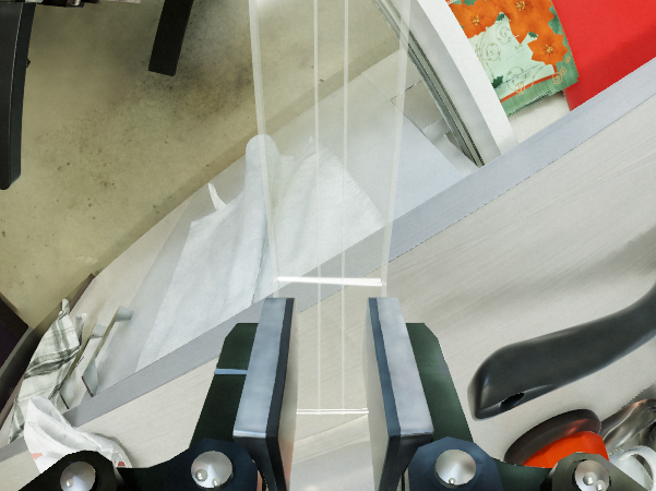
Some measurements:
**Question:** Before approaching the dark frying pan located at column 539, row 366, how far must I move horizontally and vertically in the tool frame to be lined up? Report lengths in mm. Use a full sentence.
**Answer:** The in-plane displacement from the gripper axis to the dark frying pan located at column 539, row 366 amounts to 89 mm right and 54 mm down.

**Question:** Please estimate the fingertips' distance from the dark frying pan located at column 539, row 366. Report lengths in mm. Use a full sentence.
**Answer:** The dark frying pan located at column 539, row 366 is located 111 mm from the end effector's fingertips.

